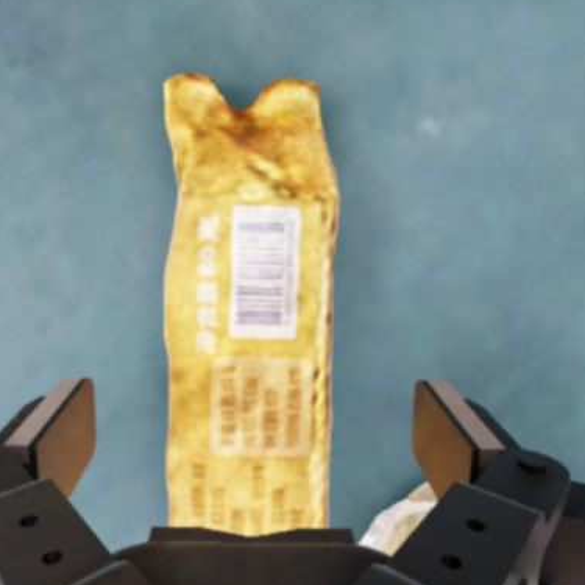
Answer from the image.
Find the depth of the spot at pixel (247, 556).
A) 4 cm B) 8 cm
B) 8 cm
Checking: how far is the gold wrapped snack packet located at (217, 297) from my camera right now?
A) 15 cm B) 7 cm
A) 15 cm
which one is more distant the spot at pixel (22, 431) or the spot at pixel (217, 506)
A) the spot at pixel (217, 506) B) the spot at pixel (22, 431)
A) the spot at pixel (217, 506)
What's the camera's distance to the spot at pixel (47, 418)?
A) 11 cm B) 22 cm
A) 11 cm
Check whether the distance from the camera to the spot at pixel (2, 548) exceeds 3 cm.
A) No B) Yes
B) Yes
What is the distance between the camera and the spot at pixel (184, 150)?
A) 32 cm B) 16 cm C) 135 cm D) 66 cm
B) 16 cm
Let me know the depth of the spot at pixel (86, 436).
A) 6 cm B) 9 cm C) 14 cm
C) 14 cm
